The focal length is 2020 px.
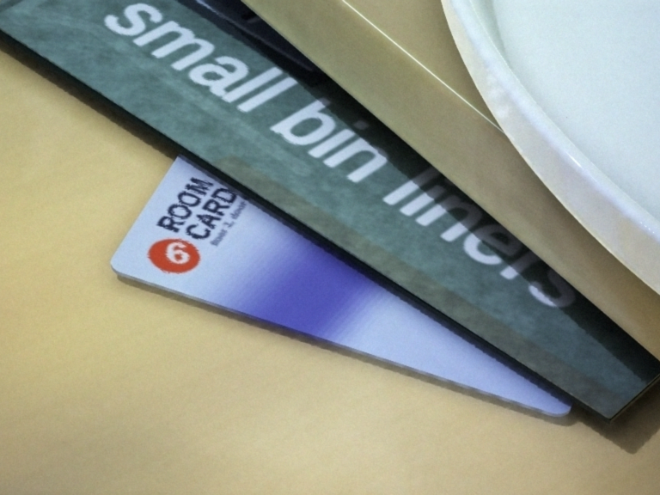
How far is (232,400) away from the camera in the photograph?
342mm

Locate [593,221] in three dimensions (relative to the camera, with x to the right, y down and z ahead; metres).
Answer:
(0.041, -0.004, 0.313)

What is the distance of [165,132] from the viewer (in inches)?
15.16

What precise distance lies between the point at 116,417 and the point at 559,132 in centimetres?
8.8

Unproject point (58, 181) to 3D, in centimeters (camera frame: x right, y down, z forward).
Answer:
(-5.1, -1.2, 37.9)

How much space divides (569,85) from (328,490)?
8.1 cm

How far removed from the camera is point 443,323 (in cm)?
36.0

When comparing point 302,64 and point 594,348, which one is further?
point 302,64

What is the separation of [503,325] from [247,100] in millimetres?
75

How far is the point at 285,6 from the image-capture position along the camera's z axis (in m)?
0.385

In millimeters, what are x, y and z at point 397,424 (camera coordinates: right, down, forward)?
(11, 30, 343)

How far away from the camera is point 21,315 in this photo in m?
0.351

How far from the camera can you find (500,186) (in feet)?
1.156

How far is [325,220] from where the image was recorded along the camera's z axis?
37.1 cm

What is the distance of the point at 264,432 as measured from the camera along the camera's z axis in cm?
33.8

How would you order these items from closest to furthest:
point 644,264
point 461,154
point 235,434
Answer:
point 644,264 → point 235,434 → point 461,154

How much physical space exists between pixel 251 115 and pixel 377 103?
3.1cm

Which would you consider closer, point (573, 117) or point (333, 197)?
point (573, 117)

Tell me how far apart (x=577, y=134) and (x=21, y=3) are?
0.131 meters

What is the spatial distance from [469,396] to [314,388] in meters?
0.027

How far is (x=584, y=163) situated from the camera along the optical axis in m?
0.309

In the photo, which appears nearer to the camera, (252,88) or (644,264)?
(644,264)

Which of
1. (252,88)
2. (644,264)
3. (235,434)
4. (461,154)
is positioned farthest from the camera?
(252,88)
